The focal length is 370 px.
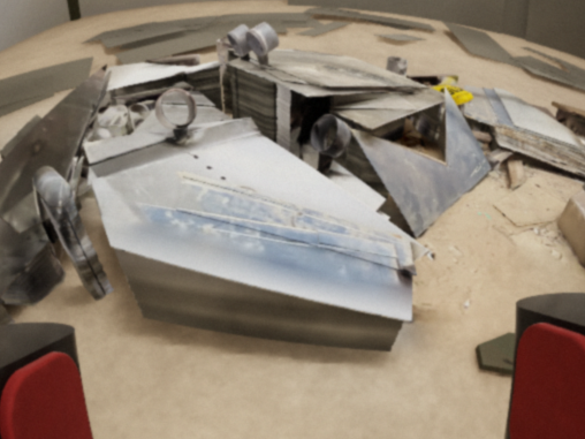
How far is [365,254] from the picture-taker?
383 millimetres

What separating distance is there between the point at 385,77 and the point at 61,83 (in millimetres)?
1102

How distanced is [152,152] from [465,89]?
0.845 meters

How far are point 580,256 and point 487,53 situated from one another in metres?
1.432

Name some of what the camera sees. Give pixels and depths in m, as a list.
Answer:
- dark angular sheet [21, 198]: 0.372 m
- large metal panel [197, 246]: 0.344 m

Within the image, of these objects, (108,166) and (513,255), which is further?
(513,255)

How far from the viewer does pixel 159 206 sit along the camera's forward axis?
1.235 ft

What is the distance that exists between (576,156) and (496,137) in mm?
220

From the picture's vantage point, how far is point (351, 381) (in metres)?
0.346

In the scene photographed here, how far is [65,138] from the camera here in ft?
1.513

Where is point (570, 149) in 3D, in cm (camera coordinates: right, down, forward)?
(64.7, -16.2, 67.2)

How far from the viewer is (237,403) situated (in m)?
0.325

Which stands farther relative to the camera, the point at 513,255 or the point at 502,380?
the point at 513,255

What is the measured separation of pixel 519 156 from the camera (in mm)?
719

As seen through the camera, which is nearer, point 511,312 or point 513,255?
point 511,312

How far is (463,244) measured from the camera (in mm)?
504

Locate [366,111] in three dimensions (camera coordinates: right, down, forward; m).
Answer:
(0.118, -0.171, 0.557)

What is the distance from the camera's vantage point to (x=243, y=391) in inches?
13.22
